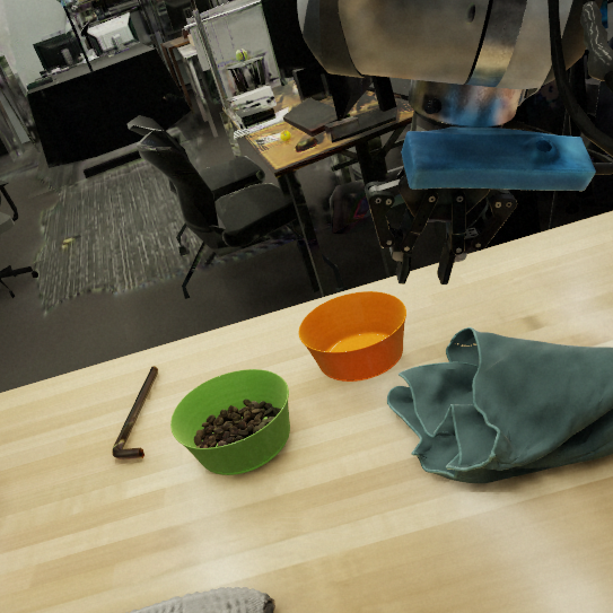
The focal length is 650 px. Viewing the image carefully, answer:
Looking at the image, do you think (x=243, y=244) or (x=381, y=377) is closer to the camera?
(x=381, y=377)

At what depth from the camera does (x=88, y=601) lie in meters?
0.527

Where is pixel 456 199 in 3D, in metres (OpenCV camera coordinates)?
(0.133, -0.095, 0.583)

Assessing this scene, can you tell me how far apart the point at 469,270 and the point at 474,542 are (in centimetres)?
42.1

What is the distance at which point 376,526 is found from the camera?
1.701 feet

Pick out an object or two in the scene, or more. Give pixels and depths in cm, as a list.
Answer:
- green bowl [248, 386]: 67.9 cm
- black hex key [117, 449]: 67.7 cm
- teal towel [475, 421]: 56.2 cm
- orange bowl [358, 351]: 65.5 cm

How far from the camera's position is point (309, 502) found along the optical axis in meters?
0.559

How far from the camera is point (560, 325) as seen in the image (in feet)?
2.243

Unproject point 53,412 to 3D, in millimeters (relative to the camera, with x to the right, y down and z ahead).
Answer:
(-317, 133, 798)

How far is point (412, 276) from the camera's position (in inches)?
33.78

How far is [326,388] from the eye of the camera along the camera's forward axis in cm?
69.4

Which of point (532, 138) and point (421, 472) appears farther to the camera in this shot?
point (421, 472)

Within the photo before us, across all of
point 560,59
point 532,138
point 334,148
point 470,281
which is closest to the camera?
point 560,59

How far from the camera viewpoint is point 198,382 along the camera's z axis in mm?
772

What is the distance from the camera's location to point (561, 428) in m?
0.513

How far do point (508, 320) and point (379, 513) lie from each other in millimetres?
291

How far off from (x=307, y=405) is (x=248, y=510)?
143 mm

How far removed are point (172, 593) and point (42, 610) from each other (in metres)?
0.117
